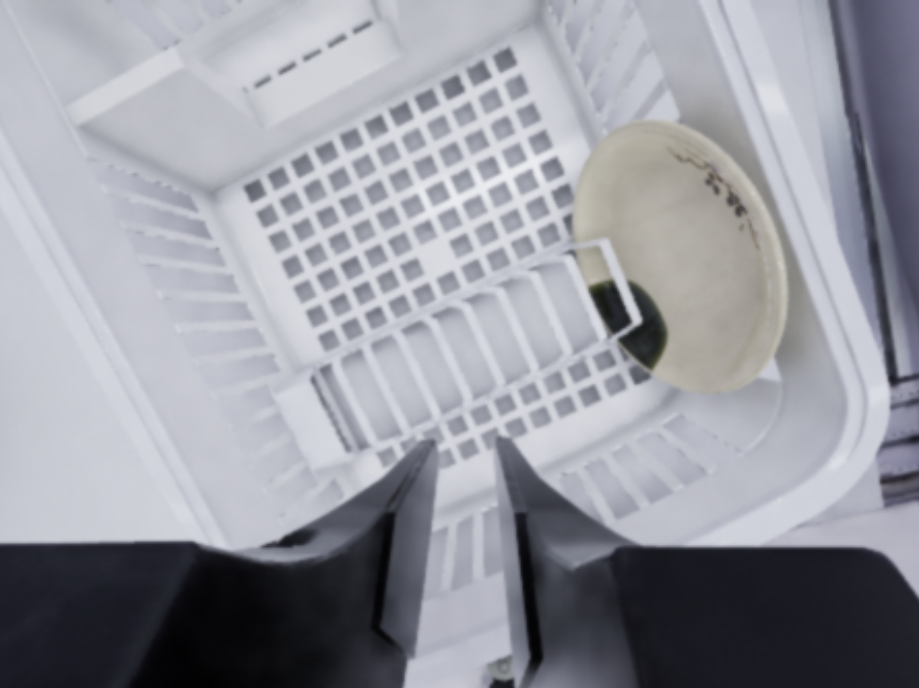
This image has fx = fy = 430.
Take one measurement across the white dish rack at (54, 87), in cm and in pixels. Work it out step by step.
True span ~ 31.8 cm
Edges: (94, 373), (776, 71)
Apparent span = sqrt((776 - 94)**2 + (373 - 71)**2) = 746 px
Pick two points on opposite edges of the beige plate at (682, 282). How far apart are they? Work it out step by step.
True span ~ 14.3 cm
Edges: (627, 123), (740, 388)
Apparent span = sqrt((740 - 627)**2 + (388 - 123)**2) = 288 px
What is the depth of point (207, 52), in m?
0.307
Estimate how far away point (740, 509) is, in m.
0.198
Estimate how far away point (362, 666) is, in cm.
7.4
